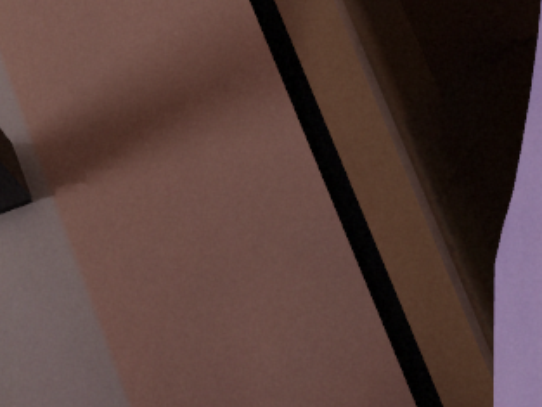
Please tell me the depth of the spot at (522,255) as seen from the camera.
13.9 centimetres
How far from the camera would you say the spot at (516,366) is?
14.2 centimetres
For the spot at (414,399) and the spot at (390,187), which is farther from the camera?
The spot at (414,399)
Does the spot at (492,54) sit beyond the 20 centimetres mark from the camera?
Yes
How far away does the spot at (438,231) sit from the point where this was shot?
38.6 centimetres
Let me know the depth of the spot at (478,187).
38.3 centimetres
